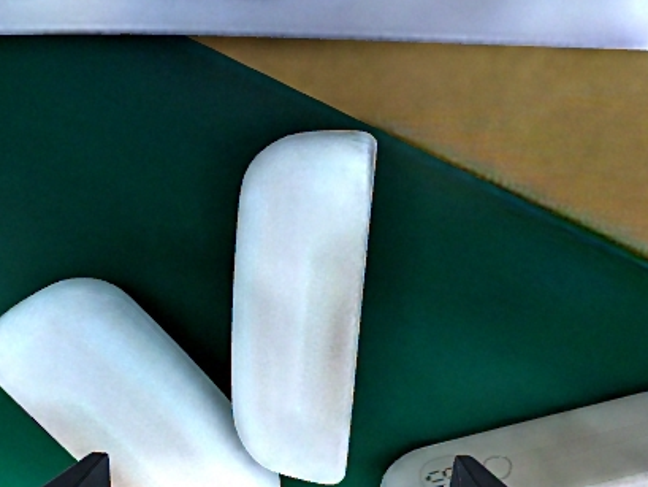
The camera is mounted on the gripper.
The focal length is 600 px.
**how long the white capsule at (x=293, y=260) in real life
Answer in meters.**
That's around 0.100 meters.

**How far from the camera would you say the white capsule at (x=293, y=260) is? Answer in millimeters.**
It's about 158 millimeters away.

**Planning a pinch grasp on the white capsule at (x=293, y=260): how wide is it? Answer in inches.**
1.4 inches

